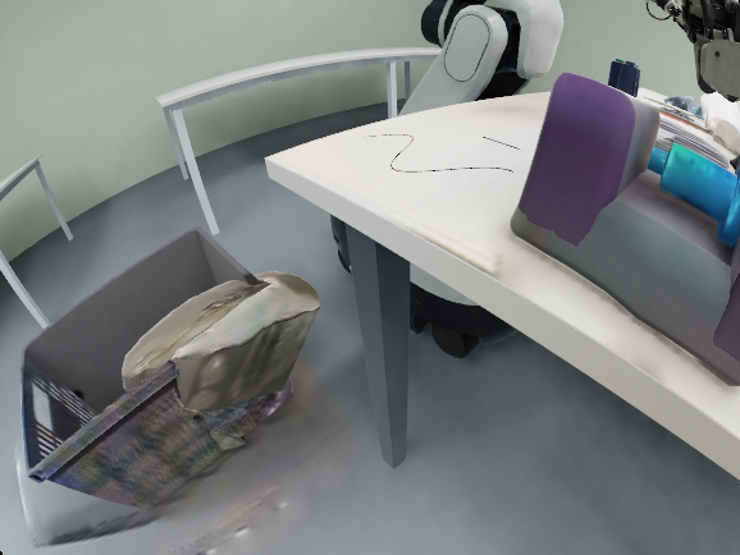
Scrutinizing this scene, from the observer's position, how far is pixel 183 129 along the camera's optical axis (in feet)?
3.77

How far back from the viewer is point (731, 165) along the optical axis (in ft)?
0.83

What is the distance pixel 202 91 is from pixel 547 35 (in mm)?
1253

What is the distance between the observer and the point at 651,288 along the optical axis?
0.271 ft

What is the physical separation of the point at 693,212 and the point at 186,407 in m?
0.73

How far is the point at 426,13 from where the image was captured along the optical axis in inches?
23.74

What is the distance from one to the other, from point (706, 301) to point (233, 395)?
73.6cm

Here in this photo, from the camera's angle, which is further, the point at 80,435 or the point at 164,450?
the point at 164,450

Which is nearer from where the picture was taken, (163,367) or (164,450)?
(163,367)

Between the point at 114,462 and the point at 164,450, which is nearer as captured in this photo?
the point at 114,462

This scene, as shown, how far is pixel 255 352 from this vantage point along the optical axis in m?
0.57

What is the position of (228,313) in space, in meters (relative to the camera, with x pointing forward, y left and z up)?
(0.540, 0.251, -0.064)

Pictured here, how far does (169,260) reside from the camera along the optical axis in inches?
30.76

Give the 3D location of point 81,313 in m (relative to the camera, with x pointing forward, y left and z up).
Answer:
(0.619, 0.759, -0.096)

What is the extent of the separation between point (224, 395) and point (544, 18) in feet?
3.25

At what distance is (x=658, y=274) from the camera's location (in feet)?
0.26

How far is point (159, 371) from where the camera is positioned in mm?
464
